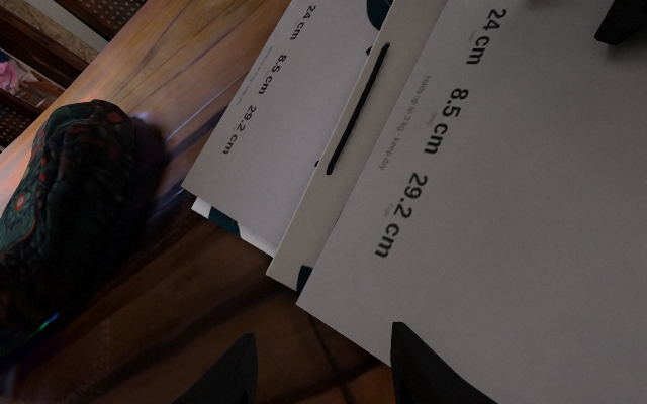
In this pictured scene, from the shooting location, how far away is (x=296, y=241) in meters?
0.232

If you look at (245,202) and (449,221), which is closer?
(449,221)

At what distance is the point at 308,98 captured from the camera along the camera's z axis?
287 millimetres

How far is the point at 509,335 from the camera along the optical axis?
149 millimetres

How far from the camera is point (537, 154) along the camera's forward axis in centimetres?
17.1

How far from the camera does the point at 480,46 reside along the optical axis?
0.686 feet

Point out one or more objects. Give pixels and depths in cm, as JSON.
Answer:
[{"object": "dark floral pouch", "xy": [88, 197], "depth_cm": 36.2}, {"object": "wooden chair", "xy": [49, 47], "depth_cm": 73.0}]

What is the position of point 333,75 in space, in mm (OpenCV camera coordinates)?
(7, -93, 283)

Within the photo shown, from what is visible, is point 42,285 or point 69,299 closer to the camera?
point 42,285

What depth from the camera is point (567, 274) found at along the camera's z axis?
0.482 feet

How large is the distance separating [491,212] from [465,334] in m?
0.054

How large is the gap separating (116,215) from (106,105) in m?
0.133

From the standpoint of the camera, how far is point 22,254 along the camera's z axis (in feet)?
1.112

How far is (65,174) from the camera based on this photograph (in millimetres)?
355

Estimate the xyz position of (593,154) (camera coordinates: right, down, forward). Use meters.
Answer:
(0.111, -0.020, 0.158)

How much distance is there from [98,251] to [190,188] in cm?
12.6

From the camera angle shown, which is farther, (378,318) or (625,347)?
(378,318)

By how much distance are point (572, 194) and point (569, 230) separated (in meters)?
0.016
